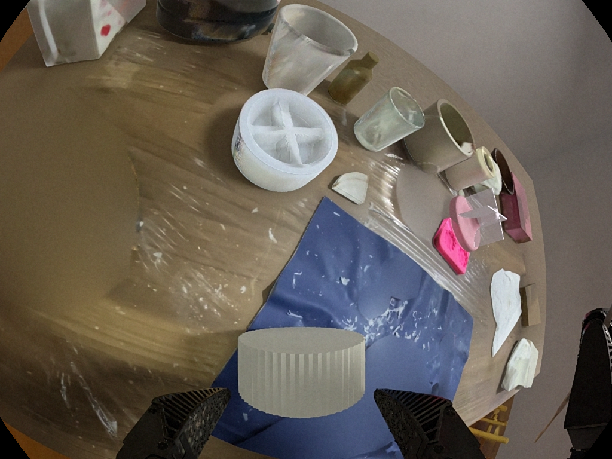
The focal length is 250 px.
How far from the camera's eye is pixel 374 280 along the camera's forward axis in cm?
24.8

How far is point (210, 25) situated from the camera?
0.628 feet

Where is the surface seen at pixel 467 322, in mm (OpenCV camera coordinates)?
(258, 148, 316)

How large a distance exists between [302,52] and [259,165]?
0.109m

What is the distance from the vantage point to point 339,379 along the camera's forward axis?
0.388 ft

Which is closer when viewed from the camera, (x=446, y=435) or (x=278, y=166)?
(x=446, y=435)

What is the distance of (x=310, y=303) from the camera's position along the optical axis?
0.682 feet

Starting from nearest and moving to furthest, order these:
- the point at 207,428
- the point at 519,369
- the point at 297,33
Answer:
the point at 207,428, the point at 297,33, the point at 519,369

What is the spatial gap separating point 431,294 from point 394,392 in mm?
202

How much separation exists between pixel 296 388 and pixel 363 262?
156 mm

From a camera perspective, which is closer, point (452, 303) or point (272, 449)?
point (272, 449)

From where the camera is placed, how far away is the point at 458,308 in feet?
1.013

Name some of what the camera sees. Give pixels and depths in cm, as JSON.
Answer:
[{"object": "white ribbed cylinder", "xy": [297, 387], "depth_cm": 11.2}, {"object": "white round mold", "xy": [268, 146], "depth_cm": 20.3}, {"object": "pink disc translucent fins", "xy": [477, 229], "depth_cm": 32.0}, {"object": "translucent glass container", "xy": [373, 129], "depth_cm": 25.5}, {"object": "olive-green pot", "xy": [432, 146], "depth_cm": 29.0}]

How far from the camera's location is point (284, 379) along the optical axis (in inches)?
4.50

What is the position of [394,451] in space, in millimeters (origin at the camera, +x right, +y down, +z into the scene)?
(116, 290, 216)

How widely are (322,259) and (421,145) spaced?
8.53 inches

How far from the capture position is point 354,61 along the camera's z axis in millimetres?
235

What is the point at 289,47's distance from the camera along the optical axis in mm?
176
